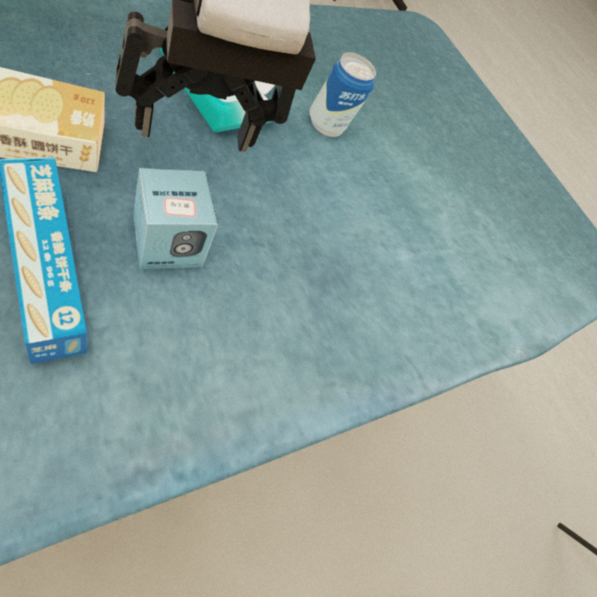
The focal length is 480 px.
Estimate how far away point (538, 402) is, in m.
1.607
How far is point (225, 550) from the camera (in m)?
1.099
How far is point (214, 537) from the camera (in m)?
1.104
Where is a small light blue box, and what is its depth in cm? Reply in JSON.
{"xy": [183, 200], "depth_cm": 49.0}
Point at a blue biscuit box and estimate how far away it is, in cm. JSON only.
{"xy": [59, 326], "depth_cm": 42.5}
